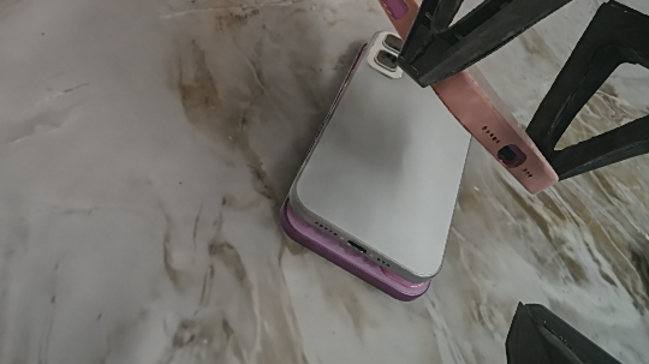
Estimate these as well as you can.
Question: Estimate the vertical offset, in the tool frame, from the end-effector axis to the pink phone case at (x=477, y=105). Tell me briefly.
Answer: The gripper should go 1.2cm up.

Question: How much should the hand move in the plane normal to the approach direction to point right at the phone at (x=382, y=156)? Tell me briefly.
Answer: Go 6.8cm to the right and 6.1cm down.

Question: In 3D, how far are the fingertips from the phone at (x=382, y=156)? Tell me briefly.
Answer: It's 17.5cm.

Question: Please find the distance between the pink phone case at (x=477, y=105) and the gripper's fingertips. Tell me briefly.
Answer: 9.5cm, roughly.

